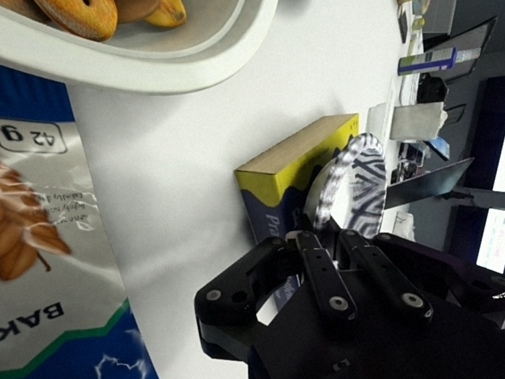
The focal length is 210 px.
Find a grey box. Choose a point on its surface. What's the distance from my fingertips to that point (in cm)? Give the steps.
Where the fingertips would meet: pixel (313, 224), depth ≈ 17.1 cm
Grey box: pixel (419, 119), depth ≈ 67.9 cm
Ahead = object depth − fingertip depth = 67.9 − 17.1 = 50.8 cm
Right of the fingertips ≈ 43.2 cm
Down from the fingertips ≈ -28.2 cm
Straight-line distance = √(ahead² + right² + down²) = √(50.8² + 43.2² + (-28.2)²) = 72.4 cm
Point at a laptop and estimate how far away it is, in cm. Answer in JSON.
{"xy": [399, 195], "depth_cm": 63.9}
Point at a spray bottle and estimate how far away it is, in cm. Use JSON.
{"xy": [450, 57], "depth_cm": 57.9}
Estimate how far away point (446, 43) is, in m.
1.101
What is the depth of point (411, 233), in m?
1.536
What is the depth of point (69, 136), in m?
0.072
